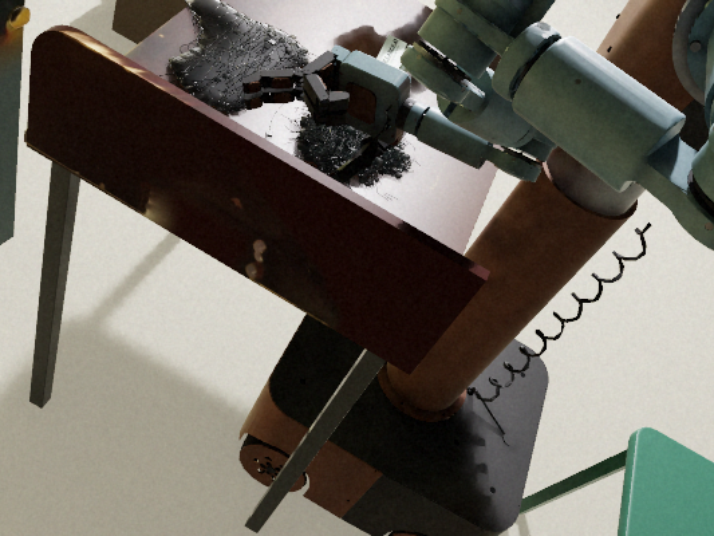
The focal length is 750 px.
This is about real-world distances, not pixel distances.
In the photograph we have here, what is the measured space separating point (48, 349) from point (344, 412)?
22.14 inches

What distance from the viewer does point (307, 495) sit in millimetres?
1492

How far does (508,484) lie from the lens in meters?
1.432

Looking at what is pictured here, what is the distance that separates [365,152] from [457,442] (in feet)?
2.230

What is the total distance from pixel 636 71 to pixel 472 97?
0.237 metres

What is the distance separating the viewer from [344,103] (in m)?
0.933

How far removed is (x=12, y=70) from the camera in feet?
4.343

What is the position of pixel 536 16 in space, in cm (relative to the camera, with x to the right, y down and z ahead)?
(16.2, -22.7, 68.7)

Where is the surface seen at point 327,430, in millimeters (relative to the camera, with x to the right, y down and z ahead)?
(-46, 251, 1158)

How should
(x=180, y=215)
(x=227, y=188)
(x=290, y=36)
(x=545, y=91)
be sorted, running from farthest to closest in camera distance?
1. (x=290, y=36)
2. (x=180, y=215)
3. (x=227, y=188)
4. (x=545, y=91)

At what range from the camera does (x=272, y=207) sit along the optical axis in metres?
0.841

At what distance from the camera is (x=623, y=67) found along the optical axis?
2.871 feet

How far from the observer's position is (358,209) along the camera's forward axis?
797mm

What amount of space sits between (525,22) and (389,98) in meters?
0.281

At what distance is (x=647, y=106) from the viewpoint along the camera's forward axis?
627 mm

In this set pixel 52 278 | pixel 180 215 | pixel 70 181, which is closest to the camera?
pixel 180 215

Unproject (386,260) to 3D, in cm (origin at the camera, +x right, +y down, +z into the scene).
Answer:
(3.2, -0.8, 82.8)

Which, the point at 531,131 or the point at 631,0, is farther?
the point at 631,0

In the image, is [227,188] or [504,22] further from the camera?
[227,188]

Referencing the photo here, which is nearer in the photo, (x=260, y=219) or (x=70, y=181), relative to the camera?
(x=260, y=219)

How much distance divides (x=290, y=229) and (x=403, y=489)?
0.687 m

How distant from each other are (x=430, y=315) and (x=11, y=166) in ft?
3.449

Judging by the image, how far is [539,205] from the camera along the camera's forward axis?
3.554 ft
